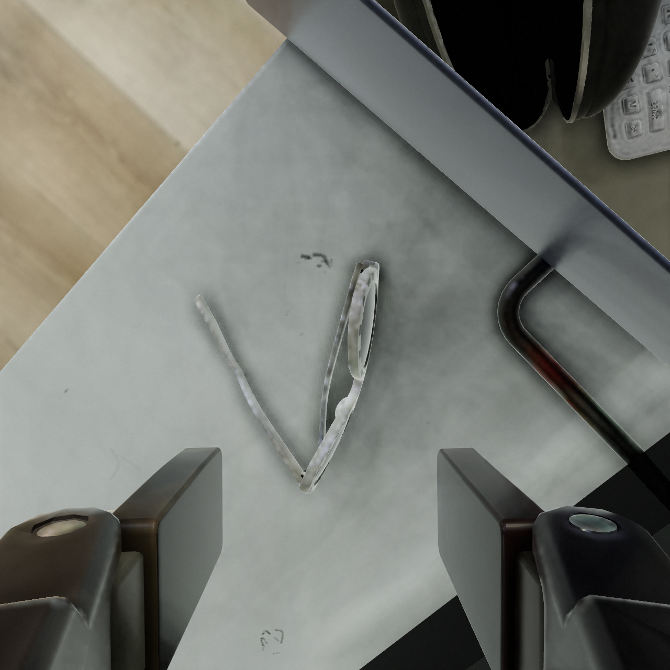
am i right that the spot at pixel 110,445 is further from camera than the glasses located at 365,271

yes

What distance separates the glasses located at 365,271 from the spot at pixel 459,222, in centimetres? Tell me briefly.

Just about 6.0cm.

Let me know the depth of the spot at pixel 101,272. In centimetres, please. Answer in a sentence.

I'd estimate 25.6cm.

Would you say the spot at pixel 619,183 or the spot at pixel 254,570 is farther from the camera? Tell me briefly.

The spot at pixel 254,570.

From where the camera stands, is the spot at pixel 106,9 or the spot at pixel 387,304 closer? Answer in a sentence.

The spot at pixel 387,304 is closer to the camera.

Does the spot at pixel 459,222 fall at a range of less than 10cm from the camera?

no

Could you tell me how far apart the spot at pixel 101,272 and the spot at pixel 110,445 really are, in centimetres? Answer in a sentence.

I'd say 10.2cm.

